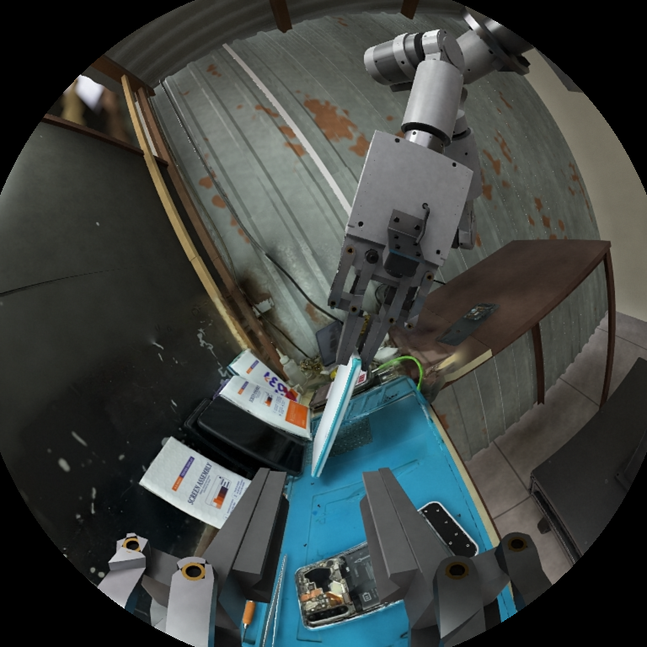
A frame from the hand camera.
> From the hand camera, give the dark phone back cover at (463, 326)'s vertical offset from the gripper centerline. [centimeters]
up: 8 cm
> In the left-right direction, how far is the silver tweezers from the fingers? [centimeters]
left: 4 cm
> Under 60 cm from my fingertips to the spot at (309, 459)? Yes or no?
yes
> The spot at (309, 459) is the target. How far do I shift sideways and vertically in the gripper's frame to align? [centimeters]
left: 2 cm and down: 12 cm
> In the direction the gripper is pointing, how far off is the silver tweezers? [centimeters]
6 cm
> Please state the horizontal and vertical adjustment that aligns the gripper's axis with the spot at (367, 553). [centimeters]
right: 4 cm and down: 13 cm
